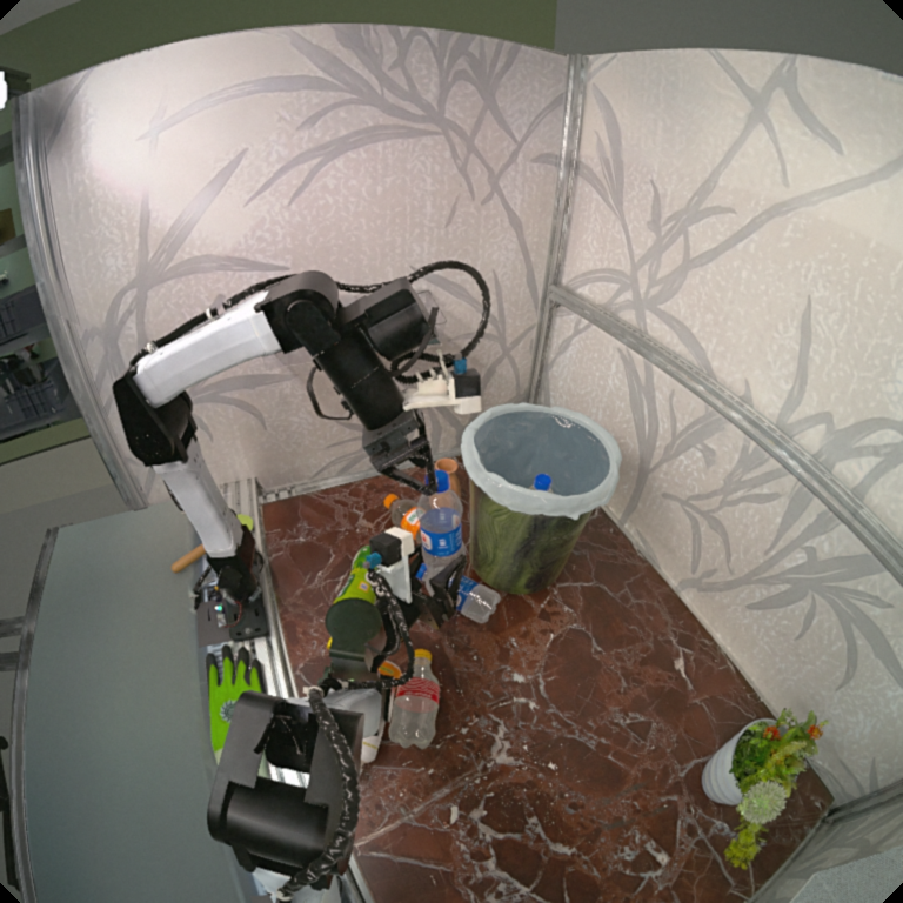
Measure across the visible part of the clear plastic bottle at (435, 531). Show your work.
Actual size ~ 5.3 cm
Opposite edges: (420, 534), (460, 528)
Size in pixels = sqrt((460 - 420)**2 + (534 - 528)**2) = 40 px
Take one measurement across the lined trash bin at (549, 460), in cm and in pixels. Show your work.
Actual size ~ 23.5 cm
Opposite edges: (462, 451), (619, 468)
Size in pixels = sqrt((619 - 462)**2 + (468 - 451)**2) = 158 px
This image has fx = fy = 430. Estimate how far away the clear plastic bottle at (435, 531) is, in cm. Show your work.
Depth = focal length * actual size / size in pixels = 430 * 5.3 / 40 = 57.0 cm
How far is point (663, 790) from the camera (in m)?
0.447
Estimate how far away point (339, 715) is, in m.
0.249
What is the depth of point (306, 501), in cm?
89.5
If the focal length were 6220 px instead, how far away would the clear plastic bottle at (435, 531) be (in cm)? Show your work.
Depth = focal length * actual size / size in pixels = 6220 * 5.3 / 40 = 824.1 cm
